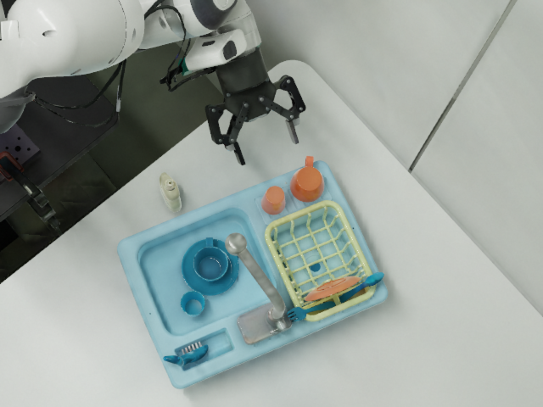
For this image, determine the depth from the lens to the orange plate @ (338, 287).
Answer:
1.56 m
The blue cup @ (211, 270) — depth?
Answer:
1.66 m
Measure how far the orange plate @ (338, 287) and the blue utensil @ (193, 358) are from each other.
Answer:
0.26 m
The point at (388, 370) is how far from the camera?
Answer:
1.68 m
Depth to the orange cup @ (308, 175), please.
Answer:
1.62 m
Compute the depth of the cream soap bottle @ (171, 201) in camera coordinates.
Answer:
1.68 m
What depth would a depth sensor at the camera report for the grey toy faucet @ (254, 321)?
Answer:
1.58 m
